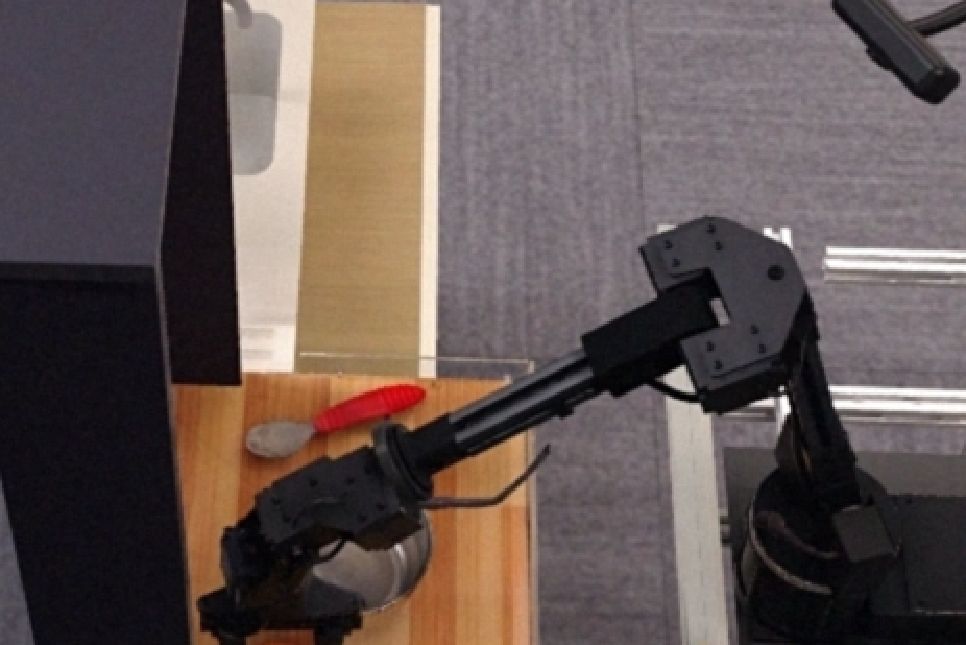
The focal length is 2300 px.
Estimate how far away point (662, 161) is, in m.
2.511
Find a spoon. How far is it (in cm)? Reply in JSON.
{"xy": [278, 439], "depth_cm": 158.9}
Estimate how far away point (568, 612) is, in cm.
217.7
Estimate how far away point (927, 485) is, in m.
1.558
